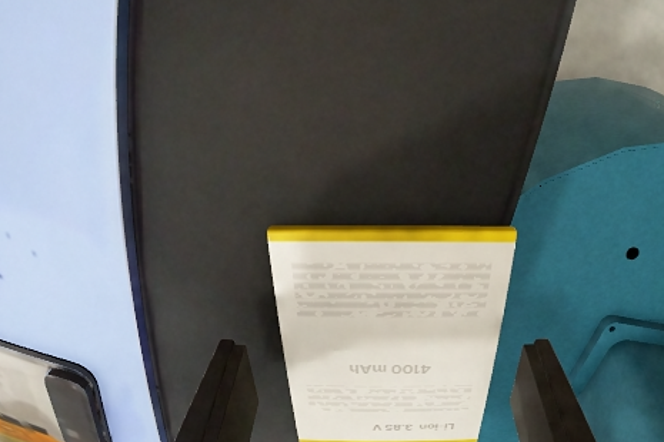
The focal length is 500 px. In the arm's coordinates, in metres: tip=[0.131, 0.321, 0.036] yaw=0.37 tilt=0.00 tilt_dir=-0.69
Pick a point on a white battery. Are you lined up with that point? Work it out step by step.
White battery: at (383, 374)
Going straight down, the gripper lands at: (384, 350)
Gap right in the picture ≈ 0.000 m
Gap up in the picture ≈ -0.010 m
Picture right, in the arm's axes = (cos(yaw), sin(yaw)) = (cos(0.37), sin(0.37)) = (0.932, 0.362)
Picture up, in the arm's axes = (-sin(yaw), cos(yaw)) = (-0.362, 0.932)
Move = gap right × picture right + gap up × picture up = 0.000 × (0.932, 0.362) + (-0.010) × (-0.362, 0.932) = (0.004, -0.009) m
New position = tip + move = (0.131, 0.321) + (0.004, -0.009) = (0.135, 0.312) m
Distance to move = √(0.004² + (-0.009)²) = 0.010 m
Lined up (within 0.02 m)? 0.010 < 0.02, so yes
